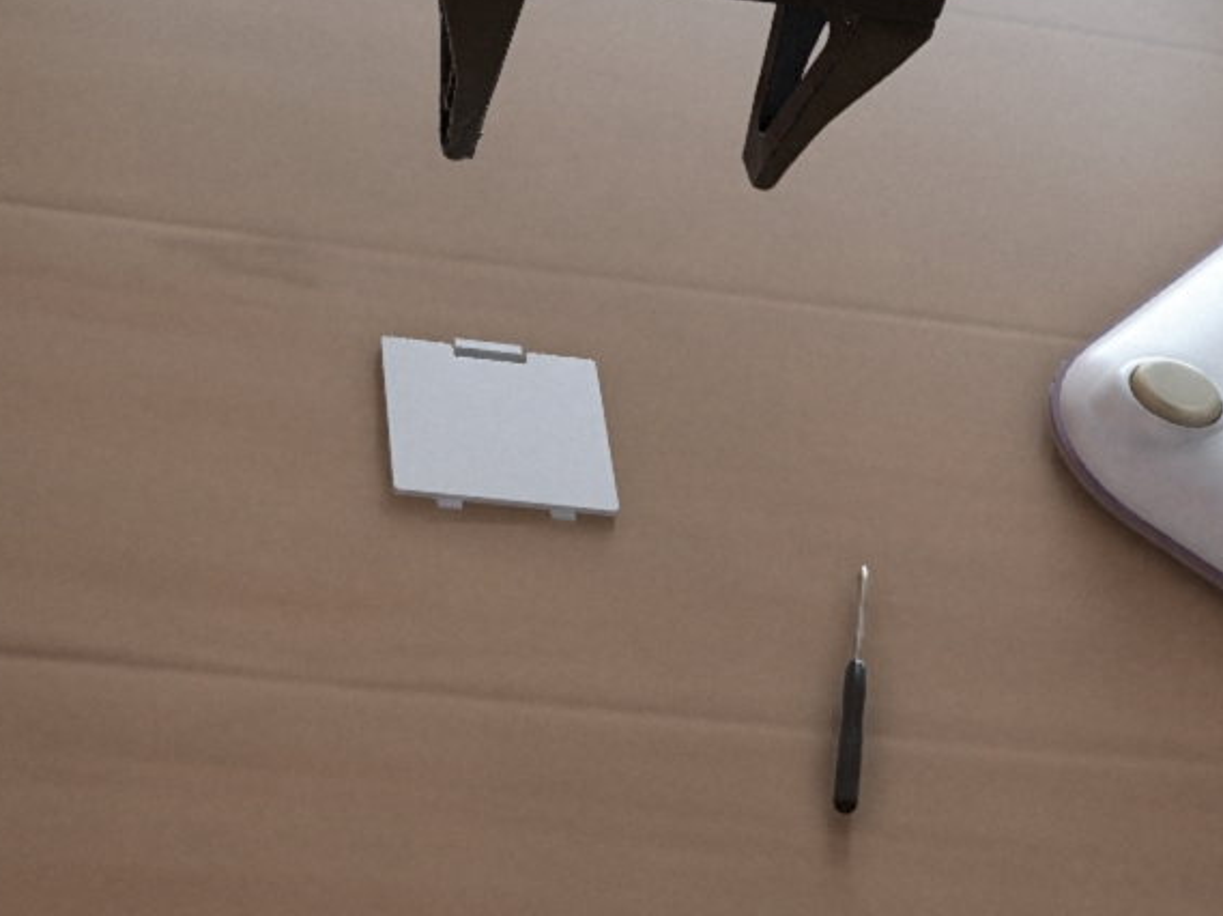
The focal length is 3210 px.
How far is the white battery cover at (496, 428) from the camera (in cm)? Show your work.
Physical size ≈ 5.9 cm
Edge pixels: (387, 428), (606, 428)
Size in pixels = 606 − 387 = 219 px
Distance from the camera = focal length × physical size ÷ size in pixels = 3210 × 5.9 ÷ 219 = 86.5 cm
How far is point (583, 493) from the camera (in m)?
0.82
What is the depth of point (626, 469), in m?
0.84
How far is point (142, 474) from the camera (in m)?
0.79
